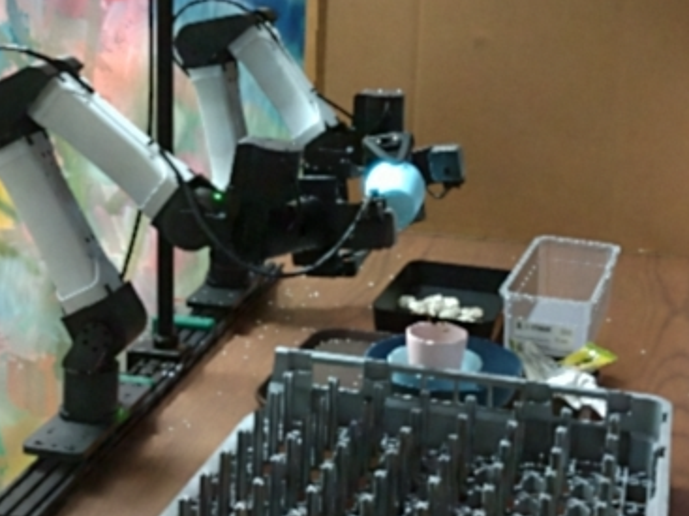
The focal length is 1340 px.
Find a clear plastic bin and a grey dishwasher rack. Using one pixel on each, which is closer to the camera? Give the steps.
Clear plastic bin: at (543, 306), depth ≈ 183.9 cm
Grey dishwasher rack: at (627, 438), depth ≈ 152.1 cm
Compare the depths: 152.1 < 183.9
Answer: grey dishwasher rack
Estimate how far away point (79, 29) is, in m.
2.658
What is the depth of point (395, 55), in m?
2.446
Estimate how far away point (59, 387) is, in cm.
278.6
